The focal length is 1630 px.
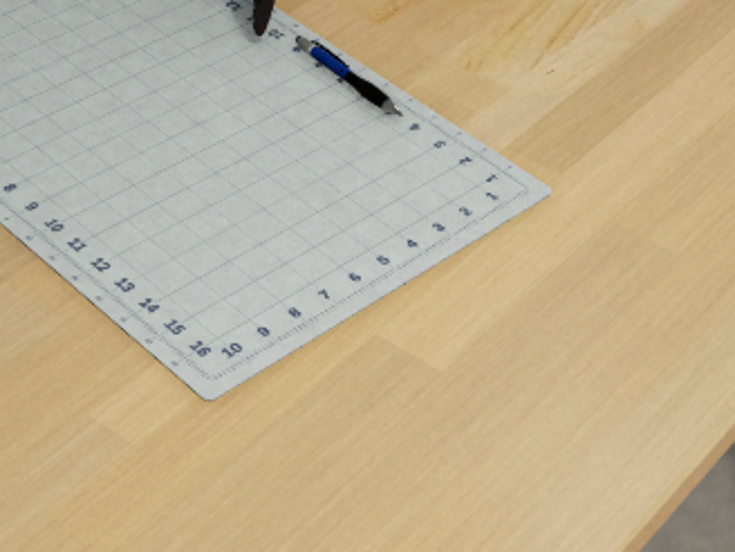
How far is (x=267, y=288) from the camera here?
1.04m

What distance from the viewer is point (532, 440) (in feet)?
3.12

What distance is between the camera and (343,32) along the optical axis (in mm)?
1260

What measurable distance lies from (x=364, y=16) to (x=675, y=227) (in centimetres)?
32.3

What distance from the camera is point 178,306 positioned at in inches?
40.26

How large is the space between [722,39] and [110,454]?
0.61m

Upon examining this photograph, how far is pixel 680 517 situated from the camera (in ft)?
6.17

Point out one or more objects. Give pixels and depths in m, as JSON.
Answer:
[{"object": "cutting mat", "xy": [115, 126], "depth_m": 1.157}]

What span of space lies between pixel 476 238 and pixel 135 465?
28.8 centimetres

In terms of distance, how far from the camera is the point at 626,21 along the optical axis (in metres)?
1.29

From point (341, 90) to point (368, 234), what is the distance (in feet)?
0.53

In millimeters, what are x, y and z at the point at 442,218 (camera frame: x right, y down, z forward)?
(51, -38, 1094)

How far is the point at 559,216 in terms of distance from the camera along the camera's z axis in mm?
1105

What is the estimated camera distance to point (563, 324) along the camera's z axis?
3.366 ft

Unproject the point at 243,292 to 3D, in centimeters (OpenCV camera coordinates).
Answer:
(-7.9, 1.1, 103.4)
